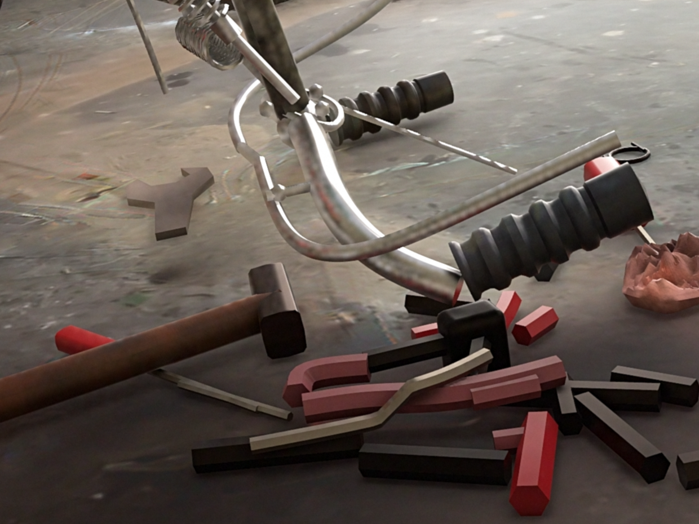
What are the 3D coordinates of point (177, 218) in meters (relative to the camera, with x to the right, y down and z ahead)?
(-0.124, -0.031, 1.042)

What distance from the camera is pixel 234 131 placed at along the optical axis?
1.060m

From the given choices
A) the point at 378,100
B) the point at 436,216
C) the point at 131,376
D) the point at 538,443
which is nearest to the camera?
the point at 538,443

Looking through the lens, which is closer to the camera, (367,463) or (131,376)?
(367,463)

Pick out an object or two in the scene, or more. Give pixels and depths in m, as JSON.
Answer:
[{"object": "pink rag", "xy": [645, 279], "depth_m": 0.807}, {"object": "red screwdriver", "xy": [168, 376], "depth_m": 0.800}, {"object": "hammer", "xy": [3, 396], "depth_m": 0.770}]

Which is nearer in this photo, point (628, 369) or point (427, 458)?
point (427, 458)

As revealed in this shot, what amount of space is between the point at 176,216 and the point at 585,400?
0.439 m

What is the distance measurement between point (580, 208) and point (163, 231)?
391 millimetres

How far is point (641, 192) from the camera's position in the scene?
0.716 metres

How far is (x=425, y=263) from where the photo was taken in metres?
0.746

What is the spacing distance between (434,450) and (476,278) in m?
0.102

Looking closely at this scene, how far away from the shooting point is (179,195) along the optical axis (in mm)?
1089

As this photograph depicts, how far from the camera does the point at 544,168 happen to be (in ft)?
2.279

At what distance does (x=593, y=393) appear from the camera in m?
0.702

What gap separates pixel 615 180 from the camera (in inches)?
28.38

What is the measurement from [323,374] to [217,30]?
0.789ft

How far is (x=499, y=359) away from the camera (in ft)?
2.455

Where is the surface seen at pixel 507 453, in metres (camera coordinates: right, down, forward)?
(0.072, 0.087, 0.657)
